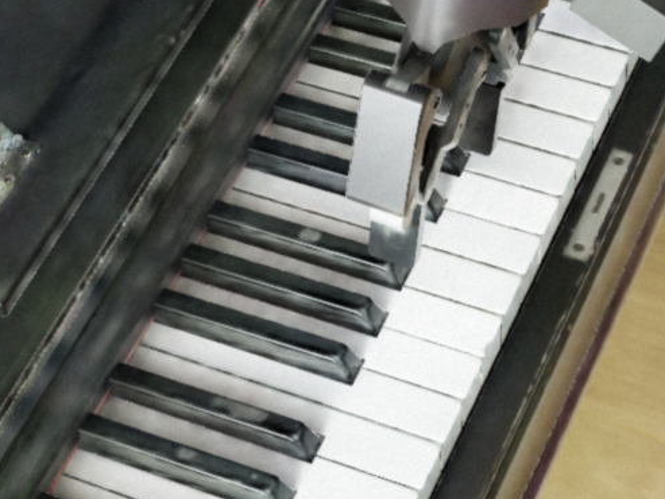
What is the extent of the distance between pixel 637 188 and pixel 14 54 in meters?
0.31

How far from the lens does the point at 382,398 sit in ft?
2.94

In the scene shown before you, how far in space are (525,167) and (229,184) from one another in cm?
13.7

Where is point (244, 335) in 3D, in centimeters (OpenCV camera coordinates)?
(-3.8, 3.7, 91.2)

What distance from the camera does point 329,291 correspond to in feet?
3.01

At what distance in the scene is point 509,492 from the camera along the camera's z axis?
91.8 centimetres

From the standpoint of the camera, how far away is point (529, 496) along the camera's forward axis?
3.122 feet

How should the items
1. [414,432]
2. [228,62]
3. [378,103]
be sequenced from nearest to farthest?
[378,103], [414,432], [228,62]

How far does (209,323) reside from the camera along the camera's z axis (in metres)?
0.92

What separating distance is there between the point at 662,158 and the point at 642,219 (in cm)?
3.2

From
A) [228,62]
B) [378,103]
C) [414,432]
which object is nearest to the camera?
[378,103]

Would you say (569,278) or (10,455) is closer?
(10,455)

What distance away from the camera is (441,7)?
2.708 ft

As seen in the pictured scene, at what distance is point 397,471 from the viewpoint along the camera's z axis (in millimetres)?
874

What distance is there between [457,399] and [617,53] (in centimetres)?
21.2

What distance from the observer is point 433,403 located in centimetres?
89.2

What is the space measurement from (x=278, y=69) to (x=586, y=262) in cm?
17.2

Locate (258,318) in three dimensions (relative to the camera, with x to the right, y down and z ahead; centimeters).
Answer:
(-3.2, 3.0, 91.3)

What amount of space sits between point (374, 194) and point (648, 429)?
962 mm

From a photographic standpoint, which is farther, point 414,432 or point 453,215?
point 453,215

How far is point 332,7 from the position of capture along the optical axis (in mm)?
1026

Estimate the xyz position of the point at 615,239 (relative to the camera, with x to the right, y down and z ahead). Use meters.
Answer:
(0.132, -0.005, 0.977)

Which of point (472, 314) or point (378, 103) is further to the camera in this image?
point (472, 314)
